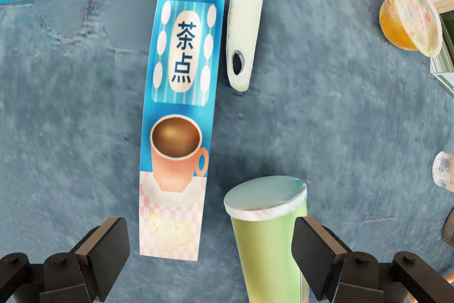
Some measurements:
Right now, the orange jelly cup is 26.8 centimeters from the gripper tips.
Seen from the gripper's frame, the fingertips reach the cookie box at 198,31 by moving 0.8 centimeters left, 12.0 centimeters up and 6.4 centimeters forward.
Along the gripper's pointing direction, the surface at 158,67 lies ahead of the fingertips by 6.4 centimeters.
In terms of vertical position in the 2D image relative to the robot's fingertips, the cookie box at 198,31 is further up.
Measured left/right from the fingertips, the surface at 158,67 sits 3.7 centimeters left.
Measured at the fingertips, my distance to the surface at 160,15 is 15.3 centimeters.
